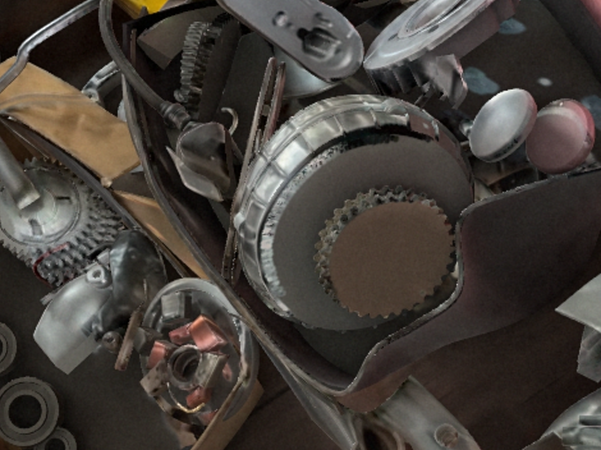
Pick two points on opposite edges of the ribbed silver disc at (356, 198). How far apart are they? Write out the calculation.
Actual size ≈ 16.7 cm
Edges: (323, 328), (384, 95)
Size in pixels = √((384 - 323)² + (328 - 95)²) = 241 px
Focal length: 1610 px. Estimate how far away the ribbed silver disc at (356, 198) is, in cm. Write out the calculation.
Depth = focal length · actual size / size in pixels = 1610 · 16.7 / 241 = 111.6 cm
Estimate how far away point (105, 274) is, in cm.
122.7
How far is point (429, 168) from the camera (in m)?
1.085
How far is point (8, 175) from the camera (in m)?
1.272
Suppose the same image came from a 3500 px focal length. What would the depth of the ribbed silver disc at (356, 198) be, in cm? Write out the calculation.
Depth = focal length · actual size / size in pixels = 3500 · 16.7 / 241 = 242.5 cm
